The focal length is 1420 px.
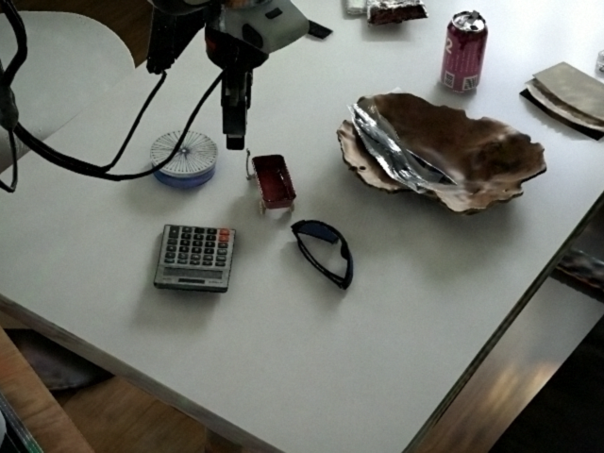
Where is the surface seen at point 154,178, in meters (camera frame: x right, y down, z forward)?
(-0.222, -0.072, 2.138)

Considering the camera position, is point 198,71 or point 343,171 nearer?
point 343,171

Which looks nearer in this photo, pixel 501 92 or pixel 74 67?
pixel 501 92

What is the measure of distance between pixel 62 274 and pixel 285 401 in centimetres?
38.0

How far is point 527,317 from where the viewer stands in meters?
2.983

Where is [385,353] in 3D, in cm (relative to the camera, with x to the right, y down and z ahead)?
(11.2, 17.0, 190.7)

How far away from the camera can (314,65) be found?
236.3cm

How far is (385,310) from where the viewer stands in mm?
1964

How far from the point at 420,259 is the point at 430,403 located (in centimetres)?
26.6

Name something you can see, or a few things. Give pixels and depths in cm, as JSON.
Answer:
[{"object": "red toy wagon", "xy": [278, 196], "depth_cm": 208.8}, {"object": "pink soda can", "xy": [459, 78], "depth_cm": 230.3}, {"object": "long grey plastic packaging", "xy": [387, 143], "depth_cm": 213.8}, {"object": "dark grey calculator", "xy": [178, 269], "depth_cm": 197.8}]

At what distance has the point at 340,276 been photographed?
1989 mm

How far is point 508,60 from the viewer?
2.399 m

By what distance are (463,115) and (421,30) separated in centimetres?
29.2

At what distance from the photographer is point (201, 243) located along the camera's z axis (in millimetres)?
2018

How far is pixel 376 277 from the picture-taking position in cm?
200.9

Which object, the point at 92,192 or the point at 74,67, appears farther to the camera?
the point at 74,67

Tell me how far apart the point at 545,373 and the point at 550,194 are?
2.633 feet

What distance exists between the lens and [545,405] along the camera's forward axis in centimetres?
213.0
